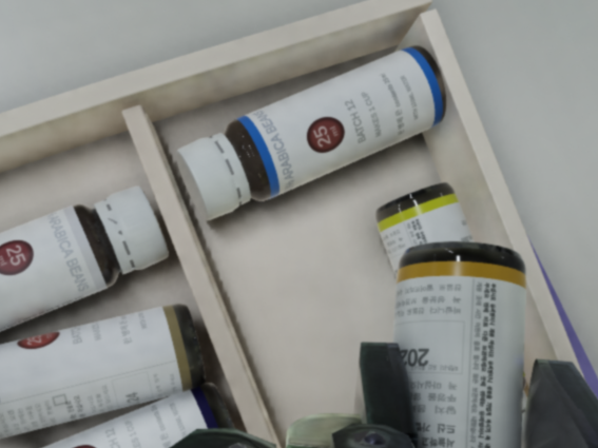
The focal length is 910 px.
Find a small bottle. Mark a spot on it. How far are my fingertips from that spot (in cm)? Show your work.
Where the fingertips would meet: pixel (453, 397), depth ≈ 17.1 cm
Small bottle: pixel (307, 137), depth ≈ 24.8 cm
Ahead = object depth − fingertip depth = 24.8 − 17.1 = 7.7 cm
Right of the fingertips ≈ -2.5 cm
Down from the fingertips ≈ -6.3 cm
Straight-line distance = √(ahead² + right² + down²) = √(7.7² + (-2.5)² + (-6.3)²) = 10.3 cm
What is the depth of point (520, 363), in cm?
16.4
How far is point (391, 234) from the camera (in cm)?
25.7
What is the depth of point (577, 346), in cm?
28.2
